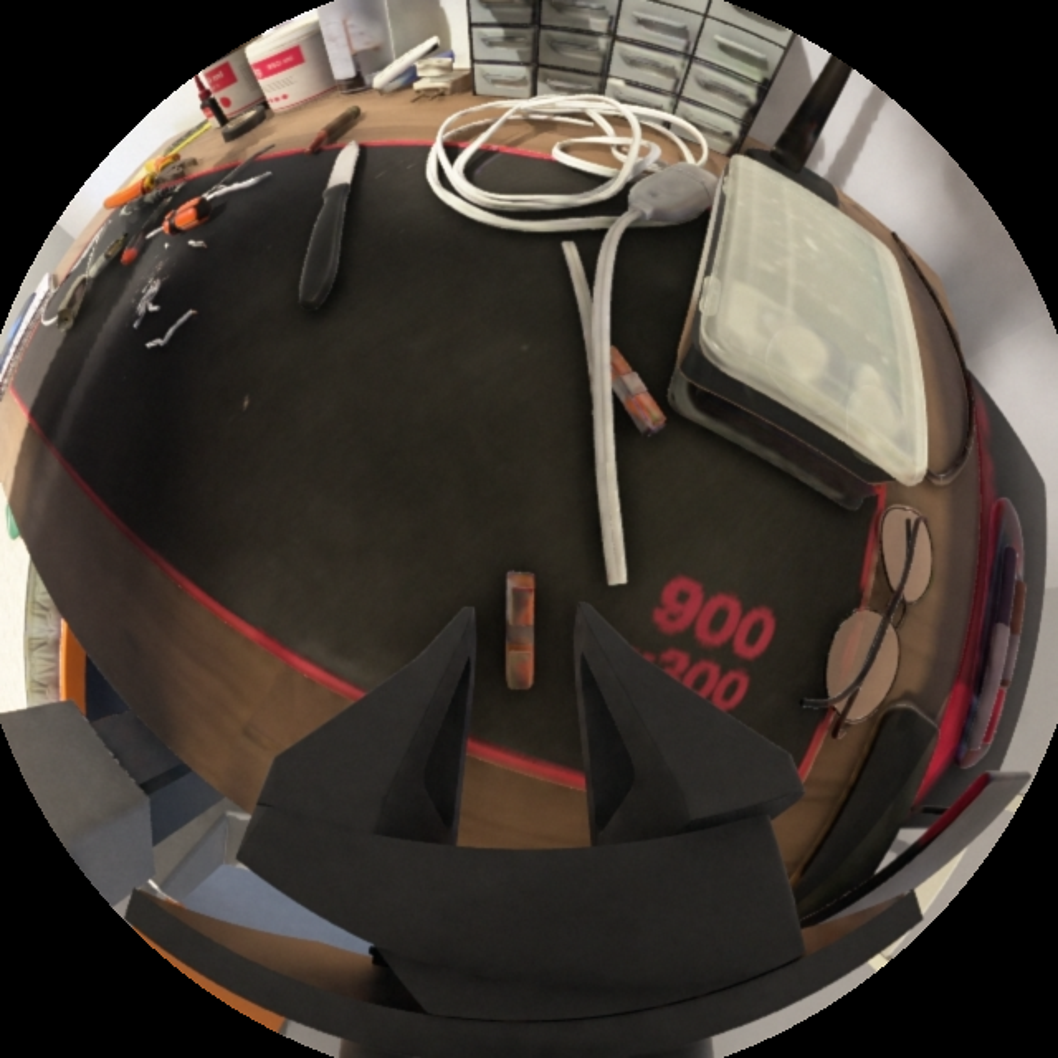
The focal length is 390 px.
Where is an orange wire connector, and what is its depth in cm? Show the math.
Position in the image: (518, 657)
Edge pixels: (519, 571), (519, 689)
Apparent span = 689 - 571 = 118 px
Actual span ≈ 3.9 cm
Distance = focal length * actual span / apparent span = 390 * 3.9 / 118 = 12.9 cm
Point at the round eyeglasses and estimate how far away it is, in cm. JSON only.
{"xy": [860, 680], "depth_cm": 11.6}
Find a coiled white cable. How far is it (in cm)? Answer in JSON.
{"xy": [635, 176], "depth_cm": 14.1}
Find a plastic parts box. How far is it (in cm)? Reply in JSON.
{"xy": [820, 316], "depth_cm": 9.6}
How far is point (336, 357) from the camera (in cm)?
13.9
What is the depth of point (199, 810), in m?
0.272
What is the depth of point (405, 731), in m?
0.052
